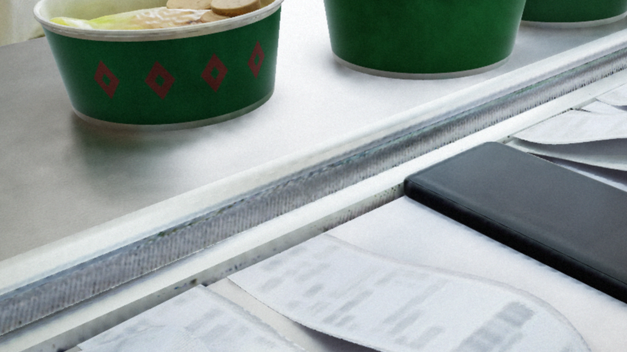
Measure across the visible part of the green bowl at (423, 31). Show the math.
Real size ≈ 14.1 cm
Edges: (325, 11), (522, 11)
Size in the image = 522 - 325 = 197 px
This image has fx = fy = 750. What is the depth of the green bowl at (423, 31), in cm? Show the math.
Depth = focal length * real size / size in the image = 750 * 14.1 / 197 = 53.7 cm
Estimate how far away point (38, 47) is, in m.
0.634
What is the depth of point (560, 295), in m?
0.307
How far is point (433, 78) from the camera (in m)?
0.531
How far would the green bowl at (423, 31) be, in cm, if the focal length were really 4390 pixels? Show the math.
Depth = focal length * real size / size in the image = 4390 * 14.1 / 197 = 314.2 cm
